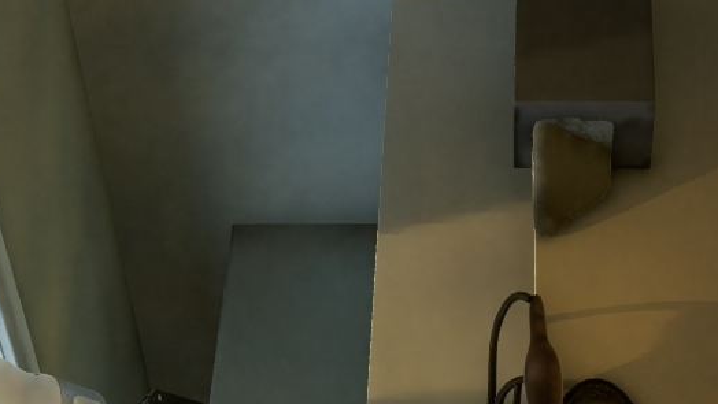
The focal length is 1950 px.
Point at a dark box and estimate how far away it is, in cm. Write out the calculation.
Pixel: (581, 73)
Edge pixels: (515, 36), (653, 36)
Span in the image = 653 - 515 = 138 px
Physical span ≈ 11.8 cm
Depth = focal length * physical span / span in the image = 1950 * 11.8 / 138 = 166.7 cm
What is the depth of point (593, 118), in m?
1.66
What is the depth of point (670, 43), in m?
1.80
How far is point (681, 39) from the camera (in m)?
1.80
